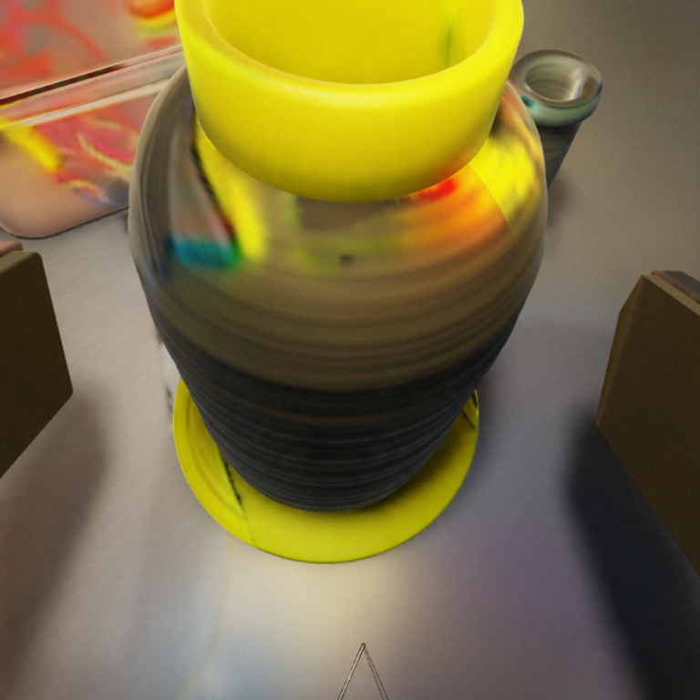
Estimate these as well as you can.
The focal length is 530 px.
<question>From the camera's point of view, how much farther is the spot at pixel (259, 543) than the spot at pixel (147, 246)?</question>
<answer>5.8 centimetres</answer>
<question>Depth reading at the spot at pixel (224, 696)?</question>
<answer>10.2 centimetres</answer>
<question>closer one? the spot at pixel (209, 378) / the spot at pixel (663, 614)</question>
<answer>the spot at pixel (209, 378)</answer>
